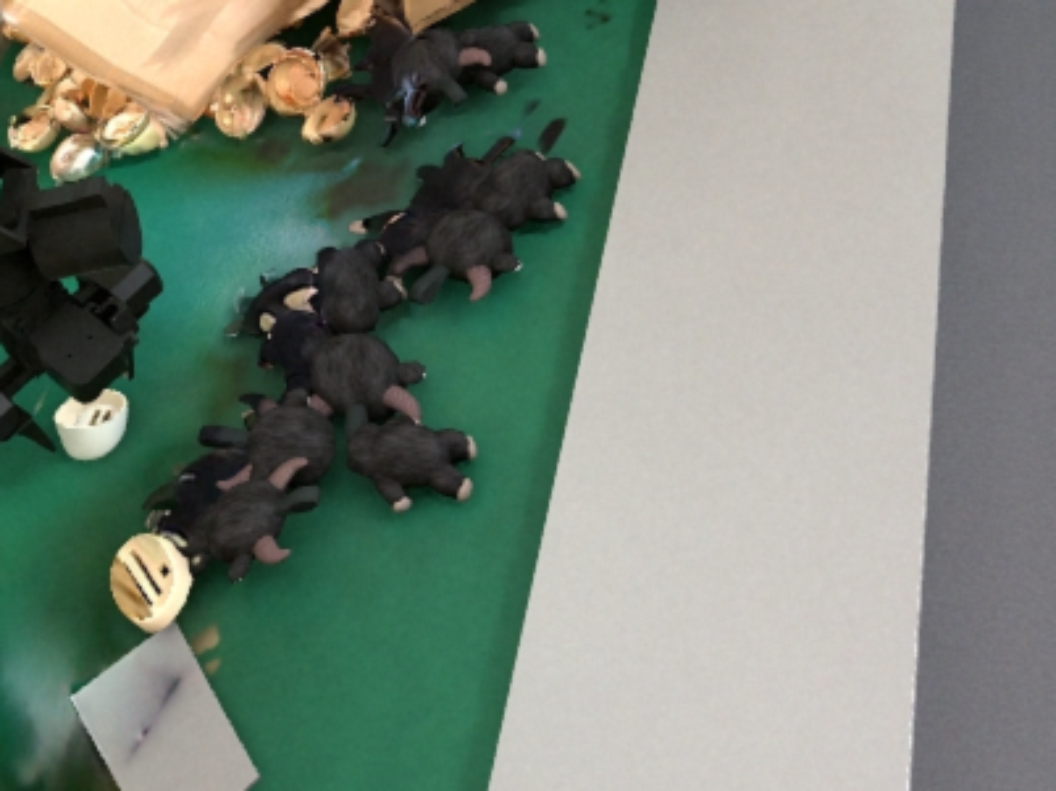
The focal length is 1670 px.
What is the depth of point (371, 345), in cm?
123.2
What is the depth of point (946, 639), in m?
1.73
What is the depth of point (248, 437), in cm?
120.3
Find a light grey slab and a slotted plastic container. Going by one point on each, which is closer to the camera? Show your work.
Light grey slab: at (182, 758), depth: about 109.7 cm
Slotted plastic container: at (85, 437), depth: about 127.5 cm
Comparison: 109.7 < 127.5
Answer: light grey slab
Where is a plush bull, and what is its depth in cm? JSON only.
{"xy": [237, 540], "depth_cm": 113.6}
